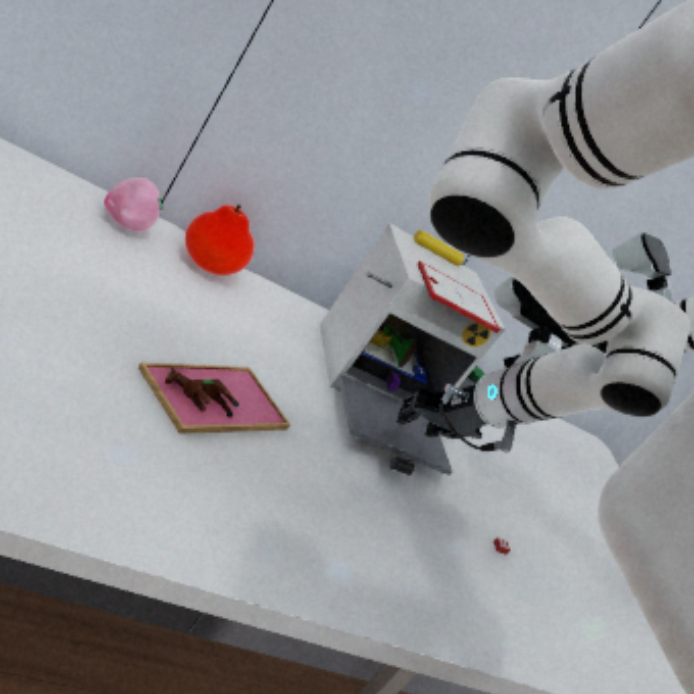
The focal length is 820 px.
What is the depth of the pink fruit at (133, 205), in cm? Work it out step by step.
Actual size ≈ 6.3 cm
Edges: (117, 222), (155, 184)
Size in the image = sqrt((155 - 117)^2 + (222 - 184)^2) = 54 px
Distance from the camera = focal length * actual size / size in the image = 820 * 6.3 / 54 = 95.7 cm
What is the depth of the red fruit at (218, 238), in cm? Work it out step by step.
Actual size ≈ 8.4 cm
Edges: (208, 210), (232, 275)
Size in the image = sqrt((232 - 208)^2 + (275 - 210)^2) = 69 px
Distance from the camera = focal length * actual size / size in the image = 820 * 8.4 / 69 = 99.8 cm
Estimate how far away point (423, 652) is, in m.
0.733
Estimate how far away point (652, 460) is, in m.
0.511
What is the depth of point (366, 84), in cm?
102.8
